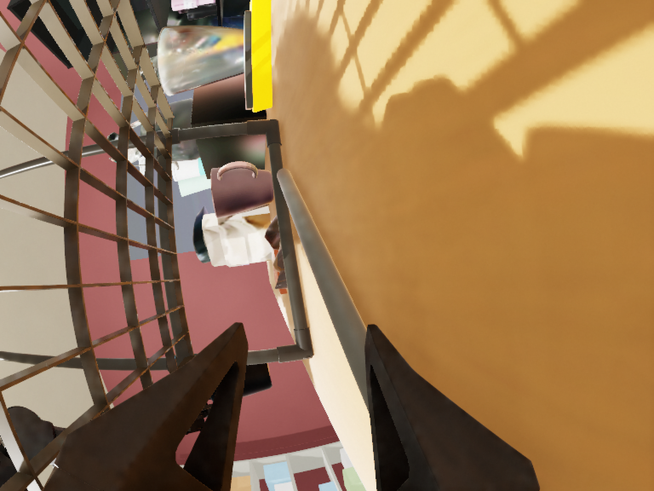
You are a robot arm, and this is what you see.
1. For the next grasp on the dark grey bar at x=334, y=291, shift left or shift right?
right
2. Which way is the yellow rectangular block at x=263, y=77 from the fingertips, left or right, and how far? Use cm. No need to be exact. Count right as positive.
-8
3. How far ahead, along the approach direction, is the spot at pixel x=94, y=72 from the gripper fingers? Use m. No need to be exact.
0.05
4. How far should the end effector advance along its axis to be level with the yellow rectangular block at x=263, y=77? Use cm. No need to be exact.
33
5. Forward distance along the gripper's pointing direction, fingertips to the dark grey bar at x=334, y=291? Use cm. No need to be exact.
4
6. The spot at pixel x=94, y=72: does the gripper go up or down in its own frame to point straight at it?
up
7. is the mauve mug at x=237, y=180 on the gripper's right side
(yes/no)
no
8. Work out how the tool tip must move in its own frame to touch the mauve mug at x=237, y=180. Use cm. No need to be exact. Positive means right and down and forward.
-14, 5, 37
